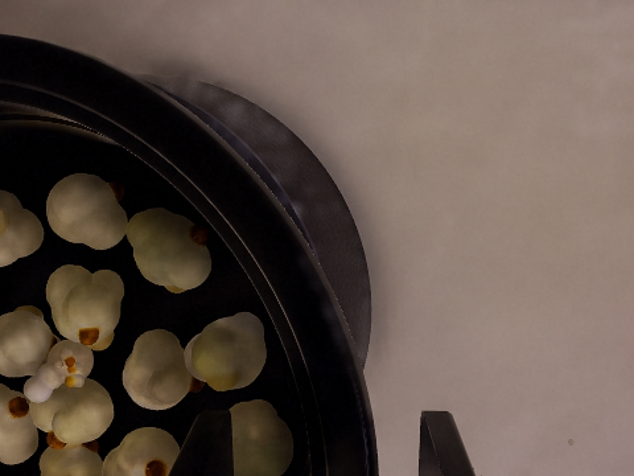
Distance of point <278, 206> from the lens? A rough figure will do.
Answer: ~15 cm
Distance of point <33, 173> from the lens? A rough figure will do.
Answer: ~22 cm
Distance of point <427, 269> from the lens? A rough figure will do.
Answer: ~24 cm
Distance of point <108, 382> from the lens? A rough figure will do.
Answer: ~22 cm
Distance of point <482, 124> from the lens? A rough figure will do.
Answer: ~23 cm
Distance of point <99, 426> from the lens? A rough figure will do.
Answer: ~20 cm
